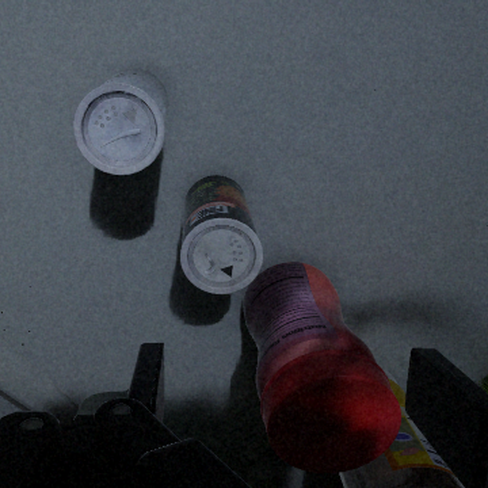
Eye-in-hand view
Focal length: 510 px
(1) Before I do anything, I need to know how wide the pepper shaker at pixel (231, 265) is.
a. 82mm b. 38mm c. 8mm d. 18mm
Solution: b.
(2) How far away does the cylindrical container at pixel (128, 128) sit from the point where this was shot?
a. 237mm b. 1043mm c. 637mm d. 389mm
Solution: a.
